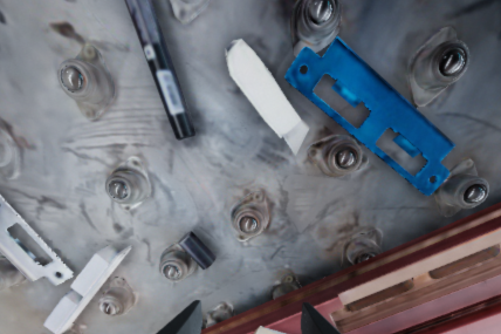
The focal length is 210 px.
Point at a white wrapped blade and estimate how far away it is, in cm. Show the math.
Pixel: (273, 106)
Endpoints: (228, 45), (301, 141)
Size in pixels = √((301 − 228)² + (141 − 45)²) = 121 px
True size ≈ 7.8 cm
Depth = focal length × true size / size in pixels = 210 × 7.8 / 121 = 13.5 cm
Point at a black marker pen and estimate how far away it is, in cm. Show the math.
Pixel: (150, 46)
Endpoints: (145, 58), (168, 50)
Size in pixels = √((168 − 145)² + (58 − 50)²) = 24 px
True size ≈ 1.5 cm
Depth = focal length × true size / size in pixels = 210 × 1.5 / 24 = 13.1 cm
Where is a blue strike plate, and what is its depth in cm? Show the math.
Pixel: (420, 130)
Endpoints: (301, 50), (450, 173)
Size in pixels = √((450 − 301)² + (173 − 50)²) = 193 px
True size ≈ 14.1 cm
Depth = focal length × true size / size in pixels = 210 × 14.1 / 193 = 15.3 cm
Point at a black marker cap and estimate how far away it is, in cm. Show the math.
Pixel: (198, 247)
Endpoints: (183, 236), (211, 264)
Size in pixels = √((211 − 183)² + (264 − 236)²) = 40 px
True size ≈ 3.3 cm
Depth = focal length × true size / size in pixels = 210 × 3.3 / 40 = 17.3 cm
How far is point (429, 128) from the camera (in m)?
0.146
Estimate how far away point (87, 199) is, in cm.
16.9
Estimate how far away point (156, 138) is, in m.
0.154
